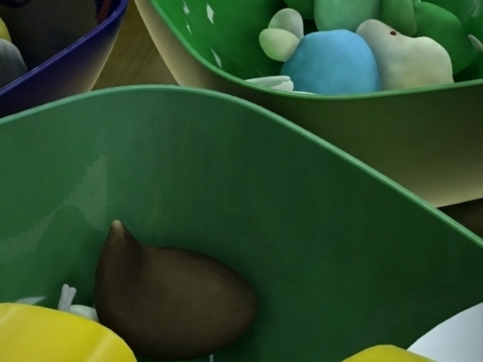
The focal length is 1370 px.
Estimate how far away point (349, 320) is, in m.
0.387
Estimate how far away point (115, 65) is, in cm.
59.3
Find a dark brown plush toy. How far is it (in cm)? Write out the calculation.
Position in the image: (129, 291)
Endpoints: (95, 275), (245, 333)
Size in the image = sqrt((245 - 95)**2 + (333 - 275)**2) = 161 px
Physical size ~ 4.6 cm
Depth = focal length * physical size / size in the image = 1370 * 4.6 / 161 = 39.1 cm
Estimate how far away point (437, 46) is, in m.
0.524
